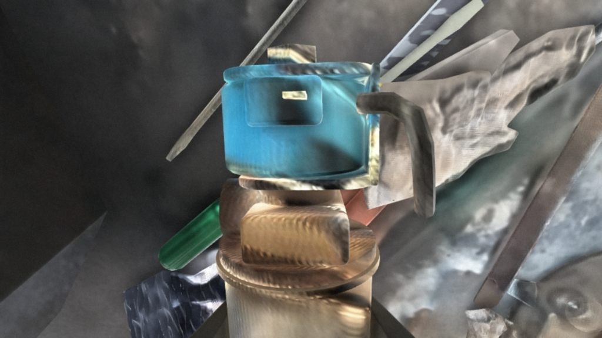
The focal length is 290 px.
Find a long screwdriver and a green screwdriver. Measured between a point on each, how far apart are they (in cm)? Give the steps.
Long screwdriver: pixel (260, 47), depth: about 15.7 cm
Green screwdriver: pixel (190, 244), depth: about 19.0 cm
Offset in the image plane: about 12.4 cm
Depth offset = 19.0 - 15.7 = 3.3 cm
Straight-line distance = sqrt(offset in the image plane^2 + depth offset^2) = sqrt(12.4^2 + 3.3^2) = 12.8 cm
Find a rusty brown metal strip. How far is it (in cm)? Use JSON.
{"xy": [490, 292], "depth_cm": 23.7}
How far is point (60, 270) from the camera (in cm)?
14.2
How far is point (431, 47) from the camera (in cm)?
16.3
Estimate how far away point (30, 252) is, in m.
0.115
